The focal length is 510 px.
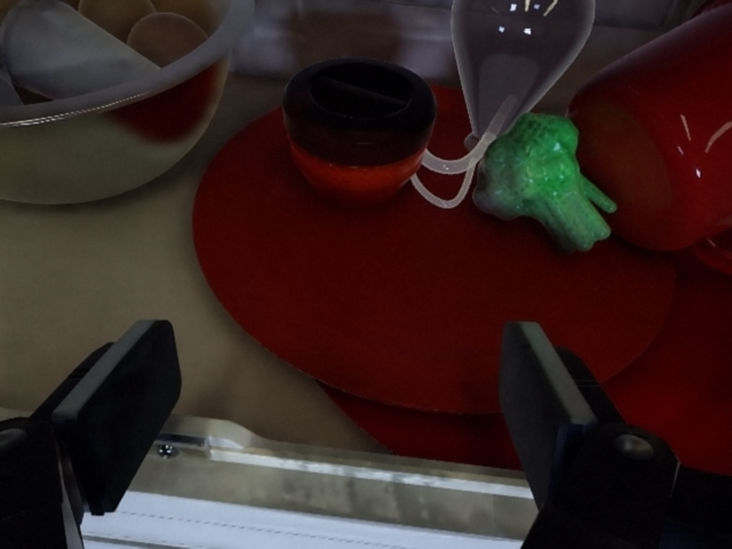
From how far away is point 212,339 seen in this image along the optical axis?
0.638 feet

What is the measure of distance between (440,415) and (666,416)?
8.0 cm

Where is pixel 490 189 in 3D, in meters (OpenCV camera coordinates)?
(0.053, -0.036, 0.218)

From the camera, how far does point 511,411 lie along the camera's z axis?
10.9cm

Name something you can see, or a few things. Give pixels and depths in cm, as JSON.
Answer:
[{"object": "dark pot lid", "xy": [387, 106], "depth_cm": 21.9}, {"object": "small red pot", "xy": [371, 185], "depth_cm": 22.3}]

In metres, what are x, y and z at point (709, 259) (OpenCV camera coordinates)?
(0.131, -0.006, 0.195)

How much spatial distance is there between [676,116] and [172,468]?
7.25 inches

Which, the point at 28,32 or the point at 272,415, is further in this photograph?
the point at 28,32

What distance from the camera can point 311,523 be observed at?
0.409ft

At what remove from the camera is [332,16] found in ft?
0.986

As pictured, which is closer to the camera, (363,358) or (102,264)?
(363,358)

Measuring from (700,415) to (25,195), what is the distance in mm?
268

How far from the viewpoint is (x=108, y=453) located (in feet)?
0.293

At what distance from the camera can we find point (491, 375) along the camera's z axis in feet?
0.585

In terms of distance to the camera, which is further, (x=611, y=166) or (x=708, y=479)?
(x=611, y=166)

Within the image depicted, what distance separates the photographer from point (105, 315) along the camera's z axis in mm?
199

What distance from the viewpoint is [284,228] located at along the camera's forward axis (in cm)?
23.1

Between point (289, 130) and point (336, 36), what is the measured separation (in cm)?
12.3
